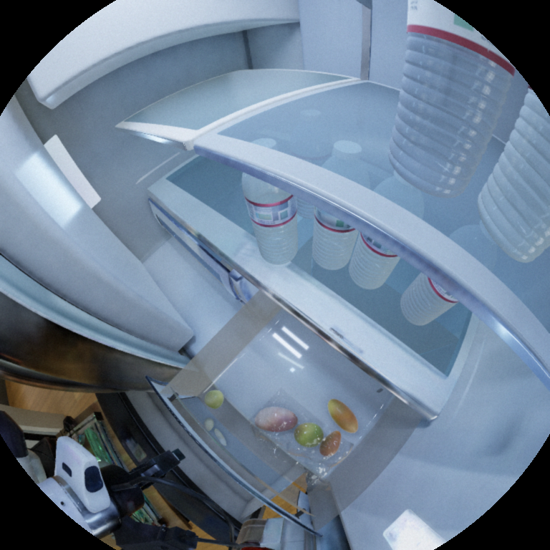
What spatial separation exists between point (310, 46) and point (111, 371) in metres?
0.77

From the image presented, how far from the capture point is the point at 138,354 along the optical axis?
0.873 feet

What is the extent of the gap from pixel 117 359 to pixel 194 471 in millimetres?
466

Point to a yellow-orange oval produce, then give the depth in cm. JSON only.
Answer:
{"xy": [344, 417], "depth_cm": 33.9}

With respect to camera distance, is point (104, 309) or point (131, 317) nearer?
point (104, 309)

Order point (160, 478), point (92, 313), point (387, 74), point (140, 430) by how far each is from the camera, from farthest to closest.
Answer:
point (140, 430) > point (387, 74) > point (92, 313) > point (160, 478)

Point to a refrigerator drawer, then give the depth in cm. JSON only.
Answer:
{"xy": [284, 382], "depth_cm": 43.3}

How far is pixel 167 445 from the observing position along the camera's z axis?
45.3cm

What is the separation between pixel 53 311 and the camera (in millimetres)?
139

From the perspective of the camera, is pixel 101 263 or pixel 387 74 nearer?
pixel 101 263

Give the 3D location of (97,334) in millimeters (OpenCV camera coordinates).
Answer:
(-217, 72, 200)

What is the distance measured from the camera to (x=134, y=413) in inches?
17.80

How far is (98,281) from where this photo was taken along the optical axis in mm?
222

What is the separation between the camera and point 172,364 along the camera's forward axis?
1.163ft

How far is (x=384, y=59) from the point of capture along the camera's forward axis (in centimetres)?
23.8

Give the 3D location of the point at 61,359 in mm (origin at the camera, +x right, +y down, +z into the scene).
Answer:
(-286, 114, 178)

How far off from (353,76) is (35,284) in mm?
636

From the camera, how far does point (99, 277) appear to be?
22.1cm

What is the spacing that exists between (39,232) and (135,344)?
21.9 cm
